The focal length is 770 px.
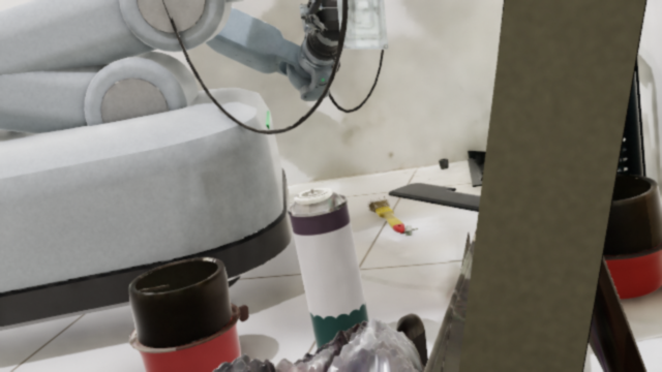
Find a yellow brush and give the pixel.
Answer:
(387, 212)

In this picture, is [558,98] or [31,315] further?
[31,315]

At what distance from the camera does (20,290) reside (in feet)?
3.316

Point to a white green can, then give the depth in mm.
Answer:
(339, 282), 848 mm

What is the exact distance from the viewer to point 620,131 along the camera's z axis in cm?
45.8

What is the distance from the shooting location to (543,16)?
452 millimetres

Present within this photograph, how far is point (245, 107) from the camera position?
116.1cm

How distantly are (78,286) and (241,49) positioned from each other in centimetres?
64.6

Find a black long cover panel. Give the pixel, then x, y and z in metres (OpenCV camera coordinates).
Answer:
[472, 202], at (0.246, 0.028, 1.350)

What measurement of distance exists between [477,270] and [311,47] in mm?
965

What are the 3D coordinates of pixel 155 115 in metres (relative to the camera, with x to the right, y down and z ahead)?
(-0.259, -0.105, 1.142)

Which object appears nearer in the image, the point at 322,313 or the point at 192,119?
the point at 322,313

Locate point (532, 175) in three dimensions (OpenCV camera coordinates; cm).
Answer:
(12.4, -0.7, 47.6)

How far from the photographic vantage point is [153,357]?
0.866 metres

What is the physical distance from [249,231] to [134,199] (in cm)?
16.1

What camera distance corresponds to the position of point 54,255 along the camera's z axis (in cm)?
100.2

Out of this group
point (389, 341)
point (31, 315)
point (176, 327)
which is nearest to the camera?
point (389, 341)

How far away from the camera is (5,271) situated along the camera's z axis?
100.2 cm

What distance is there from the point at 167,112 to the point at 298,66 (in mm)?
391

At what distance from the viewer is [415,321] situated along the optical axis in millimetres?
779
